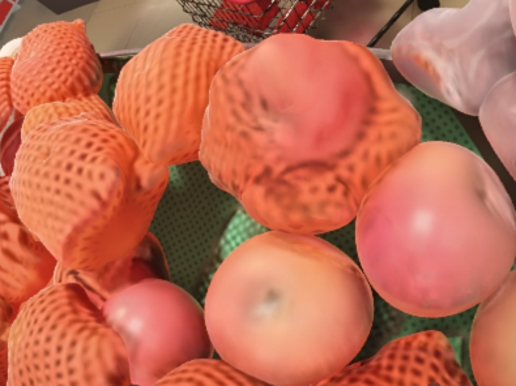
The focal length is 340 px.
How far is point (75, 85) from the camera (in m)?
0.24
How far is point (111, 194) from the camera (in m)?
0.15
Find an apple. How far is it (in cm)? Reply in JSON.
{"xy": [298, 326], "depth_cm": 13.1}
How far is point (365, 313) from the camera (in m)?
0.15
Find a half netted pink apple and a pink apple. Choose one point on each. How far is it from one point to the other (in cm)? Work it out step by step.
Half netted pink apple: pixel (311, 120), depth ≈ 14.8 cm
Pink apple: pixel (416, 219), depth ≈ 11.5 cm
Difference across the image ≈ 5.4 cm
Depth difference = 14.8 - 11.5 = 3.3 cm
Total distance = √(difference across the image² + depth difference²) = √(5.4² + 3.3²) = 6.3 cm
